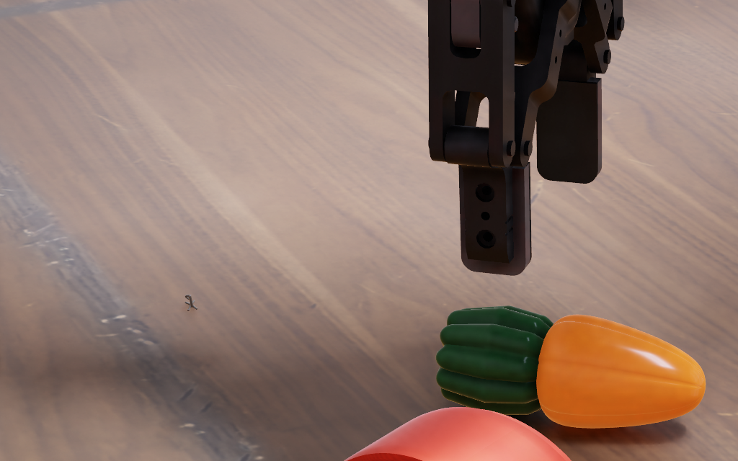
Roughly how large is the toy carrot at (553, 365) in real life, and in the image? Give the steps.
True size ≈ 9.2 cm
Edges: (443, 346), (704, 393)
Size in pixels = √((704 − 443)² + (393 − 346)²) = 265 px
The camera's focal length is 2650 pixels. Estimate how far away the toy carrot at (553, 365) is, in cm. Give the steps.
Distance from the camera = focal length × true size ÷ size in pixels = 2650 × 9.2 ÷ 265 = 92.0 cm
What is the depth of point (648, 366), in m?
0.898
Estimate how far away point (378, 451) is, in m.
0.727
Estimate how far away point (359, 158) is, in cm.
118.4
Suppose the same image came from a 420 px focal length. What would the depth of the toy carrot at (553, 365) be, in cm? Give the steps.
Distance from the camera = focal length × true size ÷ size in pixels = 420 × 9.2 ÷ 265 = 14.6 cm
